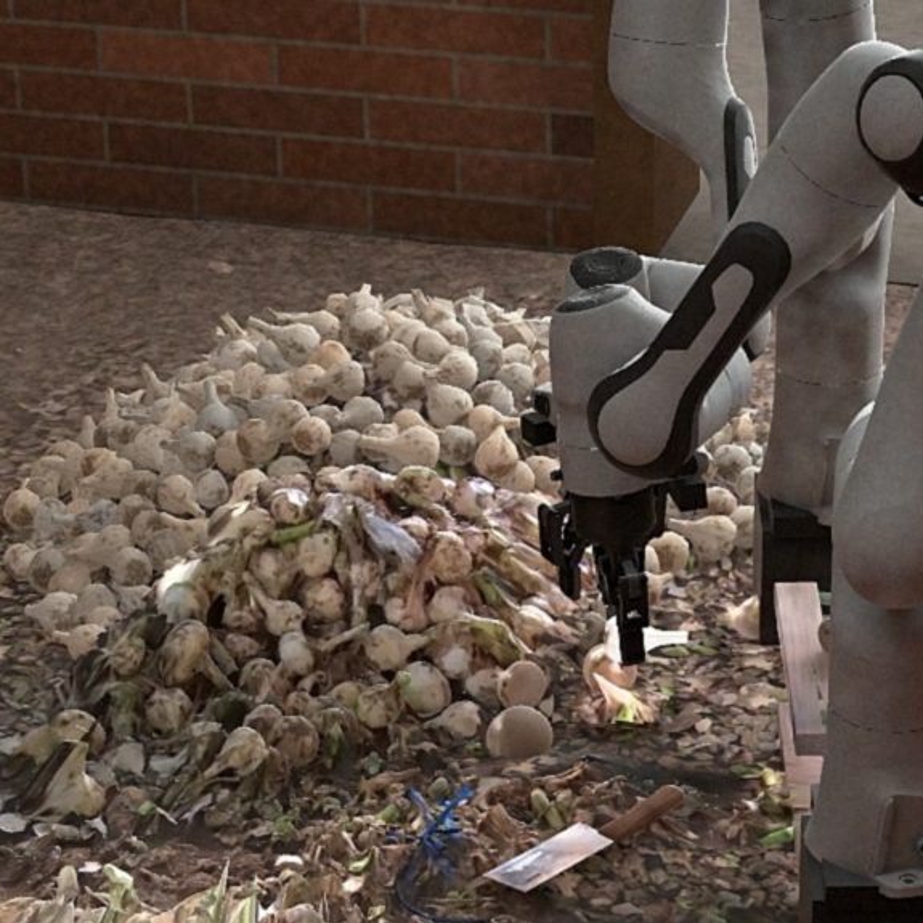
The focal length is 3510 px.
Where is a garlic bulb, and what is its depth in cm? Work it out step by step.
Location: (233, 752)
Edges: (221, 780), (256, 732)
Size in pixels = √((256 − 221)² + (780 − 732)²) = 59 px
Physical size ≈ 5.9 cm
Depth = focal length × physical size ÷ size in pixels = 3510 × 5.9 ÷ 59 = 351.0 cm
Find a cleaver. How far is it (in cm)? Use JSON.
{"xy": [533, 869], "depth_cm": 328.5}
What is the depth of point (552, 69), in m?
4.533
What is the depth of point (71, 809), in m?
3.403
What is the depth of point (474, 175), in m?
4.637
